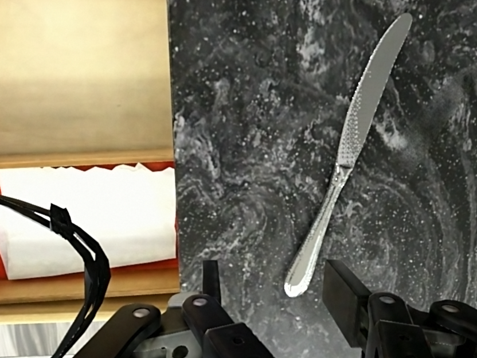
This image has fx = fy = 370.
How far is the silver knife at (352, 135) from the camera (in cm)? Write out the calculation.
Real size ≈ 22.5 cm
Opposite edges: (289, 296), (399, 16)
Size in pixels = √((399 - 289)² + (296 - 16)²) = 301 px
Depth = focal length · real size / size in pixels = 370 · 22.5 / 301 = 27.7 cm
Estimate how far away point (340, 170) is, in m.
0.281
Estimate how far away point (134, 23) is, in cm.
38.1
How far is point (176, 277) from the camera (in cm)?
43.4
